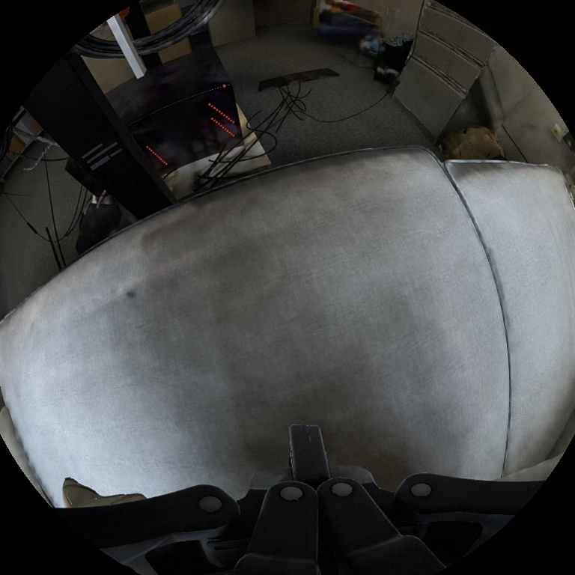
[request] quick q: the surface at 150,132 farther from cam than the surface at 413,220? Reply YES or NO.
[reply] YES
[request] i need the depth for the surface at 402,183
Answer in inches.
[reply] approximately 7.5 in
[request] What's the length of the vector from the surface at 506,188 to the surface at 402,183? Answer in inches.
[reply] approximately 8.3 in
